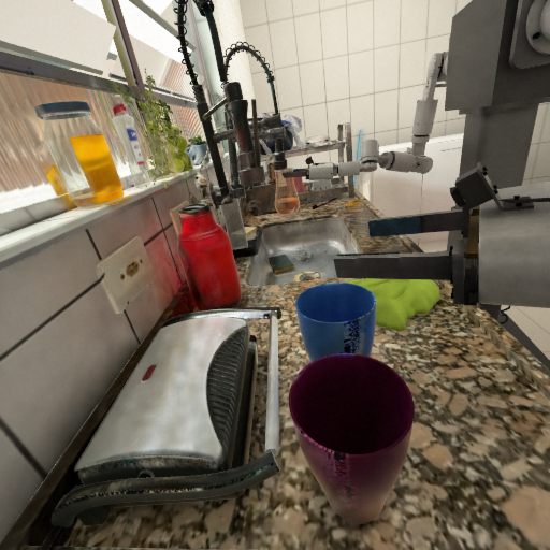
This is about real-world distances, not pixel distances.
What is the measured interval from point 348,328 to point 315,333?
36mm

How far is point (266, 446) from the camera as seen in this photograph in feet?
0.836

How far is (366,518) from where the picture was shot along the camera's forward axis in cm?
24.9

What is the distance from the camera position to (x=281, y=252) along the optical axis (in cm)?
120.3

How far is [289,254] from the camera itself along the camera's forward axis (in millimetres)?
1182

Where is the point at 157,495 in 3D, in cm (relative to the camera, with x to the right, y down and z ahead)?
(-9.6, 18.0, 23.7)

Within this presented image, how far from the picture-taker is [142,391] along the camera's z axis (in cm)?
32.8

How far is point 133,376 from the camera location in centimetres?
36.1

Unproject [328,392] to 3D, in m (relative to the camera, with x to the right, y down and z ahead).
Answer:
(0.051, 0.113, 0.279)

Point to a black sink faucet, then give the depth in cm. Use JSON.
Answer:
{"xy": [251, 156], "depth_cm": 53.0}

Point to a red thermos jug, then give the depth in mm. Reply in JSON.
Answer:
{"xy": [204, 235], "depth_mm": 528}

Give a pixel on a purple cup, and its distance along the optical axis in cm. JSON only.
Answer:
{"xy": [375, 406], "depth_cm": 27.0}

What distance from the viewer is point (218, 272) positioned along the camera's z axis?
0.554 m

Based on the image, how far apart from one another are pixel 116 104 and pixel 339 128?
46.55 inches

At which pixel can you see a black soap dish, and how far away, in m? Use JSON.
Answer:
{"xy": [256, 241], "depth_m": 0.952}

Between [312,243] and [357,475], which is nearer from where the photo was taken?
[357,475]

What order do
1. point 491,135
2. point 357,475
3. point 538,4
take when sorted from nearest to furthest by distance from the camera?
1. point 357,475
2. point 538,4
3. point 491,135

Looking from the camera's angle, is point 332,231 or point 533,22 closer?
point 533,22

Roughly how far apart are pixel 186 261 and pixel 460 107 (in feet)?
2.760

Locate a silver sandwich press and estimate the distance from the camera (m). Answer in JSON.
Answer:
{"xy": [193, 390], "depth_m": 0.317}

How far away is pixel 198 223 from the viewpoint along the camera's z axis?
0.527 meters

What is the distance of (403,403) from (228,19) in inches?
83.68

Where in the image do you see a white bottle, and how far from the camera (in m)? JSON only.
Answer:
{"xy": [127, 139], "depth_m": 0.535}
